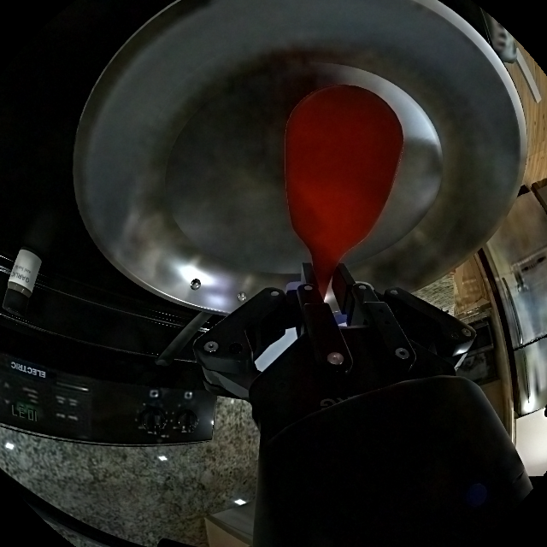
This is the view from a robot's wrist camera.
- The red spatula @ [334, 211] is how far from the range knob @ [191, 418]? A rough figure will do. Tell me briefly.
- Straight line: 0.44 m.
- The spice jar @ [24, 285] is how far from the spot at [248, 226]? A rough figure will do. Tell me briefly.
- Straight line: 0.31 m.
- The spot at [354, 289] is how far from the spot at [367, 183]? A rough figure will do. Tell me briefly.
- Straight line: 0.06 m.
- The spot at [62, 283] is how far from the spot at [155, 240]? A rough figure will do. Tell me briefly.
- Straight line: 0.28 m.
